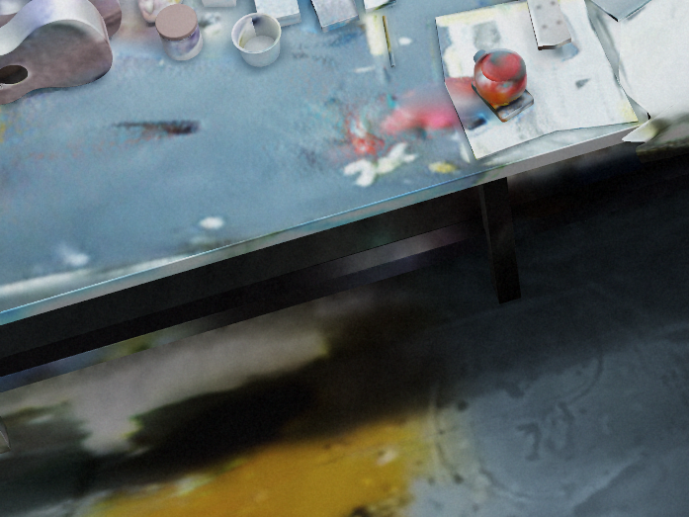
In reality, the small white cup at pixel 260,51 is 0.09m wide.
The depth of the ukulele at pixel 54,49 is 4.45m.
